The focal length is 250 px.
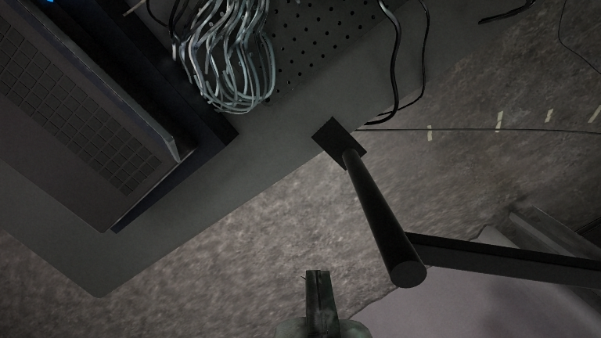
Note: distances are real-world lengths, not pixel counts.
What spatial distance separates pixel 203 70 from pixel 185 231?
1.221ft

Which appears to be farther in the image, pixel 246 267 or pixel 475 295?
pixel 246 267

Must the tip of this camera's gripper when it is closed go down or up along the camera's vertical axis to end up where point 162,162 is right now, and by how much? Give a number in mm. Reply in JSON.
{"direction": "up", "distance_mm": 69}

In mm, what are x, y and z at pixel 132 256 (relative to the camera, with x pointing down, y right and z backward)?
(220, -423, -625)

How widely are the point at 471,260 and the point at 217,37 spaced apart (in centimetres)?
46.6

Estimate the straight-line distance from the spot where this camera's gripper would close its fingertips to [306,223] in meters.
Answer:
1.654

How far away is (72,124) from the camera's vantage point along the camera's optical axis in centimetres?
36.7

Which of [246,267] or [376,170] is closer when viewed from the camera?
[376,170]

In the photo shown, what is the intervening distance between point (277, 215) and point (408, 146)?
96.6 centimetres

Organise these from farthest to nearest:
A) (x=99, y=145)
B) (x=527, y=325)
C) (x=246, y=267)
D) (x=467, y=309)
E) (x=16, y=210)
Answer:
(x=246, y=267)
(x=467, y=309)
(x=527, y=325)
(x=16, y=210)
(x=99, y=145)

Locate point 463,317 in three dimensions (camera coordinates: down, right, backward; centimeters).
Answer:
(87.5, 96.3, -146.2)

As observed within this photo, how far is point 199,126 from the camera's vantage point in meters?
0.408

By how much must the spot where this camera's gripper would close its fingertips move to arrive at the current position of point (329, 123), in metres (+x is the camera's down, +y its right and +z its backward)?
(-0.149, 0.050, -0.368)

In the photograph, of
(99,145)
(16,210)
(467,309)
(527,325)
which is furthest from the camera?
(467,309)

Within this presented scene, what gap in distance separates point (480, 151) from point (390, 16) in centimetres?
153.1

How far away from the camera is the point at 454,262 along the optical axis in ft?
0.823

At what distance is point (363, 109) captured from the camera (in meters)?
0.486

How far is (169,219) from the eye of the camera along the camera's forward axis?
0.583m

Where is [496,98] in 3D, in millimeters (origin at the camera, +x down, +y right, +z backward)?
(-395, 1105, -1397)

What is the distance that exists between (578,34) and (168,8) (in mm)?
1899

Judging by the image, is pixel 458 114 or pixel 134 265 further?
pixel 458 114

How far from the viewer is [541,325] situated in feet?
3.910

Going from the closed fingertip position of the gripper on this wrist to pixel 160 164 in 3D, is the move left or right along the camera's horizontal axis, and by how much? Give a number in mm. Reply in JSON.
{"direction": "left", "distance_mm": 228}

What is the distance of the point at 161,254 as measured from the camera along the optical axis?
2.039 feet

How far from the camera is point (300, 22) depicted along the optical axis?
0.419 meters

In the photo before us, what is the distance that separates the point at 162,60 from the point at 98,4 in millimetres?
97

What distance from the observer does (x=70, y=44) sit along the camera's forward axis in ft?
0.491
